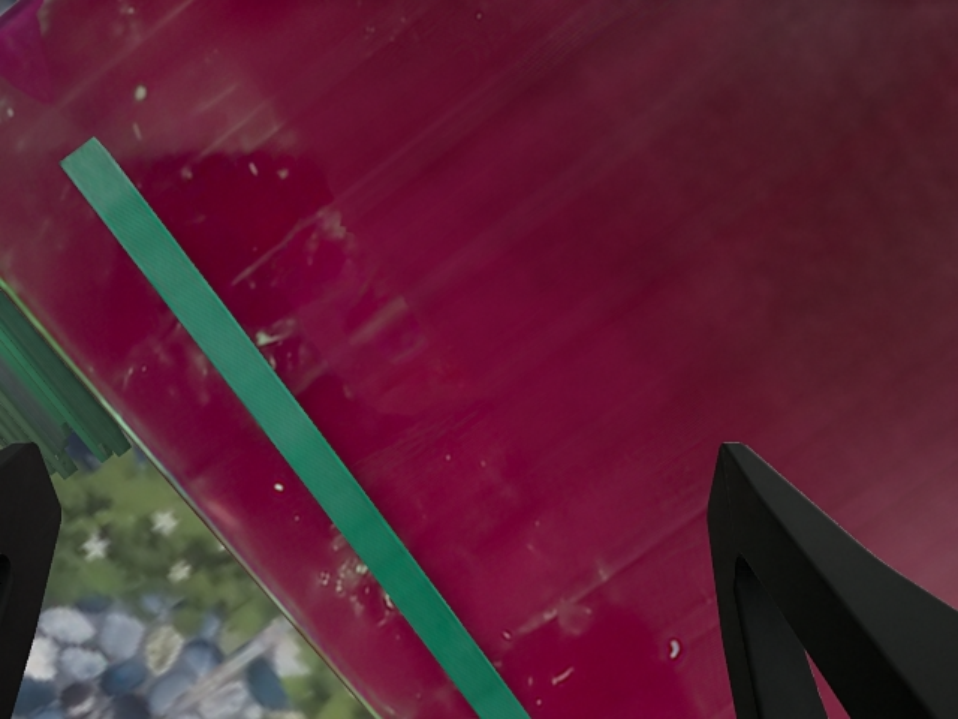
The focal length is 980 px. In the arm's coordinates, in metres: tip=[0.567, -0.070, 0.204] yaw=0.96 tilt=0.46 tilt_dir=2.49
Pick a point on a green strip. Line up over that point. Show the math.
Green strip: at (117, 213)
Spot straight below the gripper: (427, 285)
Gap right in the image ~ -0.104 m
Gap up in the image ~ 0.025 m
Image right, in the arm's axes = (cos(yaw), sin(yaw)) = (cos(0.96), sin(0.96)) = (0.574, 0.819)
Image up, in the arm's axes = (-sin(yaw), cos(yaw)) = (-0.819, 0.574)
Move = gap right * image right + gap up * image up = -0.104 * (0.574, 0.819) + 0.025 * (-0.819, 0.574) = (-0.080, -0.071) m
Target = tip + move = (0.567, -0.070) + (-0.080, -0.071) = (0.487, -0.141) m
Distance to move = sqrt((-0.080)**2 + (-0.071)**2) = 0.107 m
Lined up already (within 0.02 m)? 0.107 >= 0.02, so no
